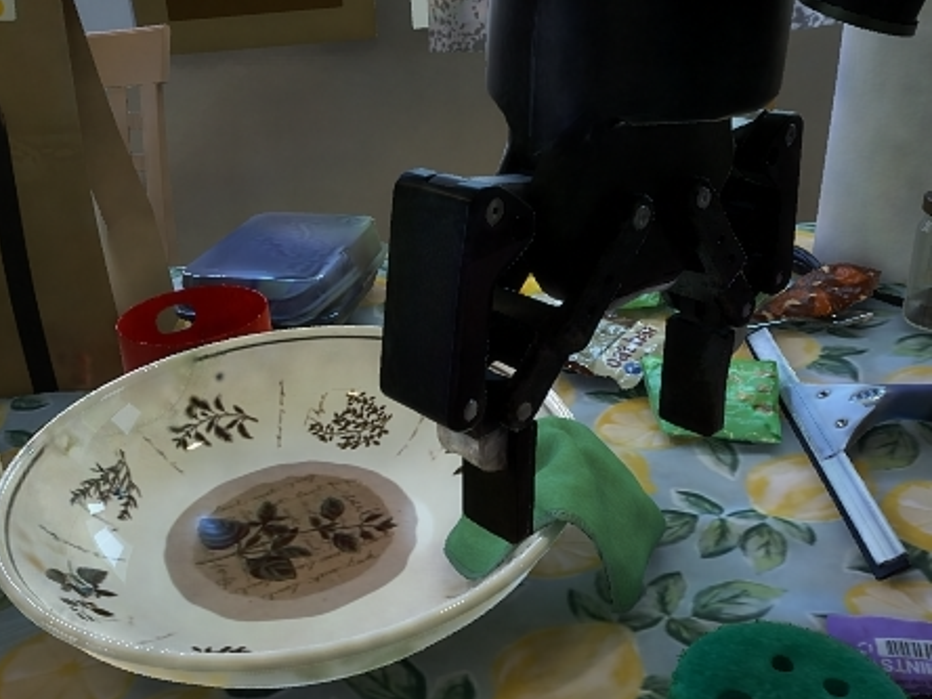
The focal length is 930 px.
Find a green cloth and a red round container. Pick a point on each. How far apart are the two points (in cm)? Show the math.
Green cloth: at (578, 477), depth: about 46.2 cm
Red round container: at (213, 324), depth: about 78.8 cm
Gap in the image plane: about 26.0 cm
Depth gap = 78.8 - 46.2 = 32.6 cm
Total distance = sqrt(gap in the image plane^2 + depth gap^2) = sqrt(26.0^2 + 32.6^2) = 41.7 cm
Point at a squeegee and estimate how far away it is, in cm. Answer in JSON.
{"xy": [857, 408], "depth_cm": 60.8}
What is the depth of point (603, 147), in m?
0.227
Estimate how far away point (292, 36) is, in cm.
183.8
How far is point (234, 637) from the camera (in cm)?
48.2
